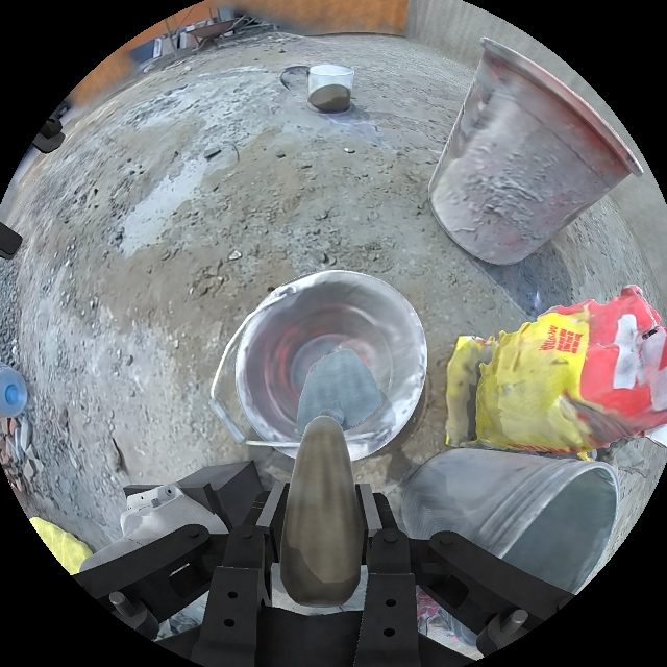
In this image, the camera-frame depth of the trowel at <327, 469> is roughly 9.9 cm.
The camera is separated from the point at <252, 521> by 7.3 cm.
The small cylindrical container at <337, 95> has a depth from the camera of 71.4 cm.
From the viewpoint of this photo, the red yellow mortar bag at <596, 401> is 15.0 cm away.
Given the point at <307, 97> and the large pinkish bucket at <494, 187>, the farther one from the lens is the point at <307, 97>.
